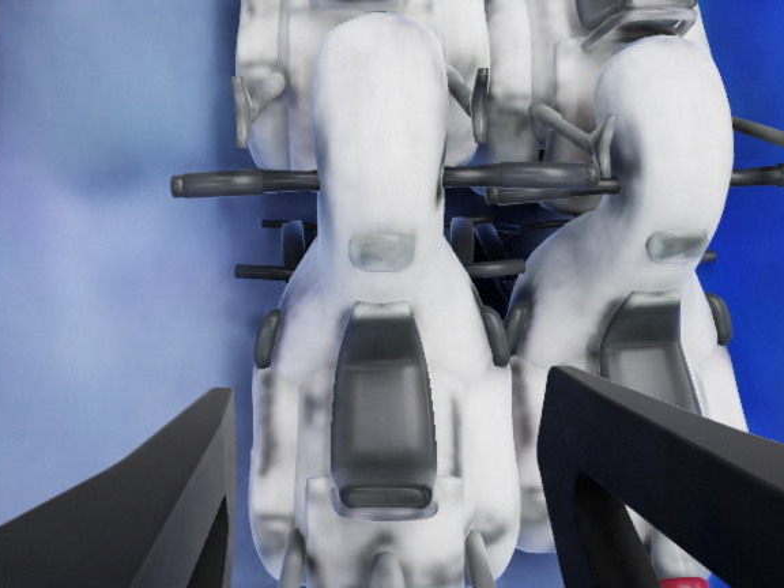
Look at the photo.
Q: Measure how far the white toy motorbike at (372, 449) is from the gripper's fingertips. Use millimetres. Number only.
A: 55
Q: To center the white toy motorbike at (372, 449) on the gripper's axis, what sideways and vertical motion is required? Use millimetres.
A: right 3, down 37
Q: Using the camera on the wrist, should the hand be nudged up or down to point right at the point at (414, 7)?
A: up
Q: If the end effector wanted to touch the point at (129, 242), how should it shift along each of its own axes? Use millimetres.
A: left 55, down 23, forward 110
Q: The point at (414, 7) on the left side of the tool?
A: nope
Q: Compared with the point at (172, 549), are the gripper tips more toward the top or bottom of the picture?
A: top
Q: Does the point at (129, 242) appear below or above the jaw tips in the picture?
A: above
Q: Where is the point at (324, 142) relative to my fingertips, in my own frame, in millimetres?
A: left 7, up 22, forward 51
